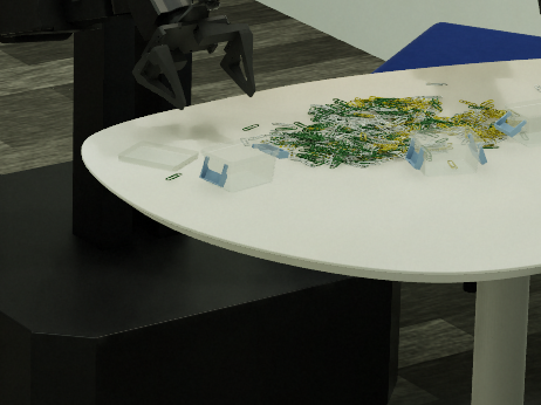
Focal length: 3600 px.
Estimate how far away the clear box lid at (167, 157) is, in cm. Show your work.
Actual span: about 8.6 cm
Endpoints: (124, 149), (191, 162)
Apparent span = sqrt((191 - 124)^2 + (162 - 149)^2) = 68 px
Distance = focal length * actual span / apparent span = 3600 * 8.6 / 68 = 455.3 cm
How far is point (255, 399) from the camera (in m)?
4.962
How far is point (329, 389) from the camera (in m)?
5.041
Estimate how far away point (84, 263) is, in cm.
500.6
